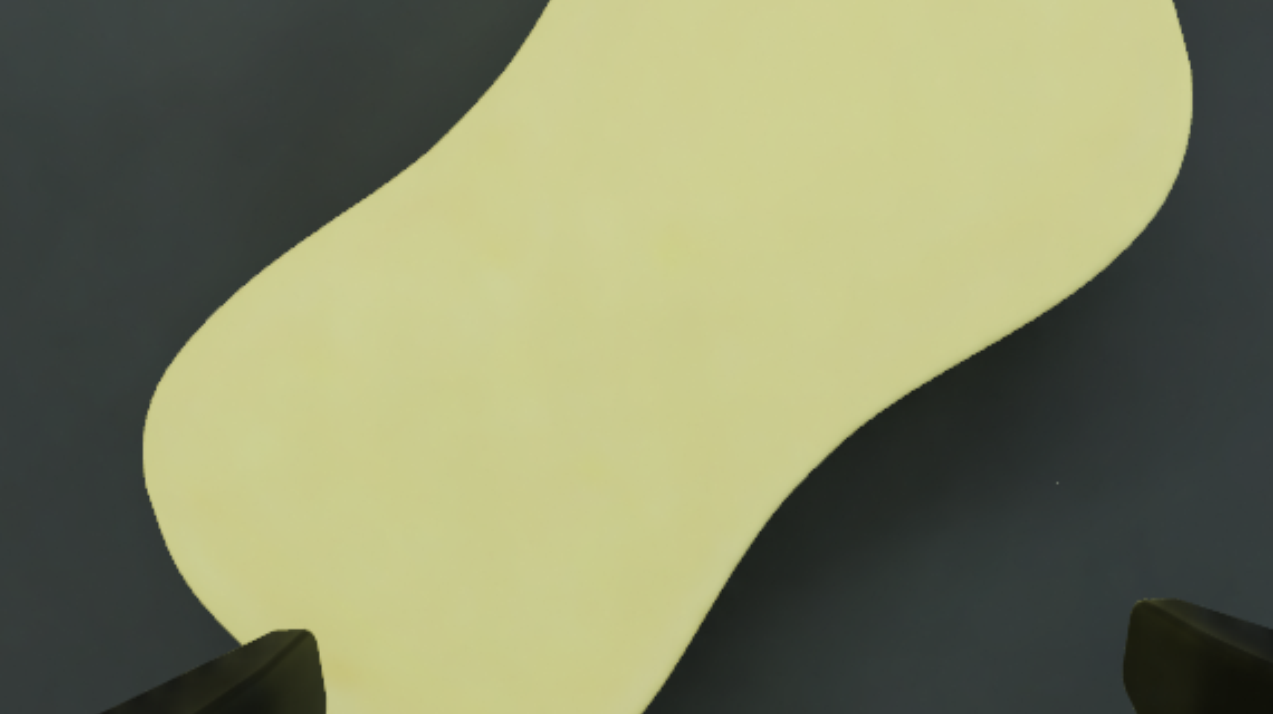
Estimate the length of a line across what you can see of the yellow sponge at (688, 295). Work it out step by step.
Real size ~ 9.9 cm
Endpoints: (489, 89), (835, 446)
Size in pixels = sqrt((835 - 489)**2 + (446 - 89)**2) = 497 px
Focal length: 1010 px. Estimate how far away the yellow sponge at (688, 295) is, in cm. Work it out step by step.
Depth = focal length * real size / size in pixels = 1010 * 9.9 / 497 = 20.1 cm
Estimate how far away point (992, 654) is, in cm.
26.9
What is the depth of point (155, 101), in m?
0.27
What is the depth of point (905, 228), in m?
0.20
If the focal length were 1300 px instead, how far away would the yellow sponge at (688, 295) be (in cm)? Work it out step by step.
Depth = focal length * real size / size in pixels = 1300 * 9.9 / 497 = 25.9 cm
